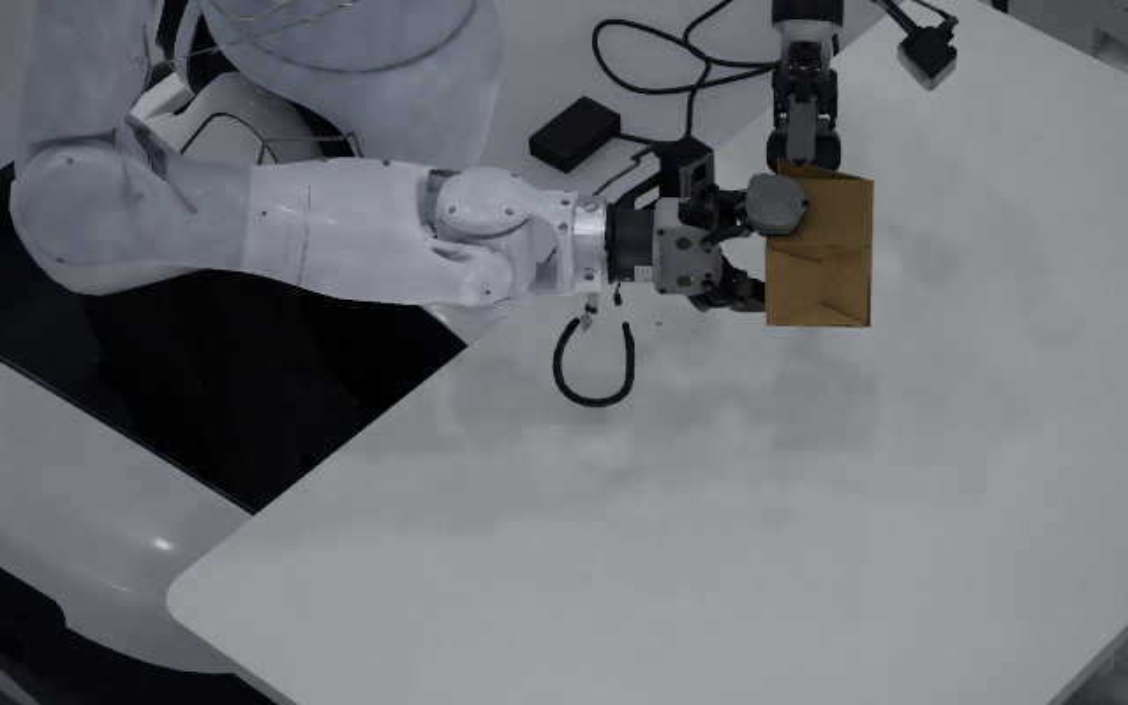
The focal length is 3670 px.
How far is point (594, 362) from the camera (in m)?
3.034
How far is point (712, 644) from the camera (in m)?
2.808
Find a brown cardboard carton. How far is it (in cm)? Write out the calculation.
Location: (839, 215)
Endpoints: (817, 326), (820, 167)
Size in pixels = √((820 - 817)² + (326 - 167)²) = 159 px
Physical size ≈ 12.5 cm
Distance = focal length · physical size / size in pixels = 3670 · 12.5 / 159 = 288.5 cm
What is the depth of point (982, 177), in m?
3.183
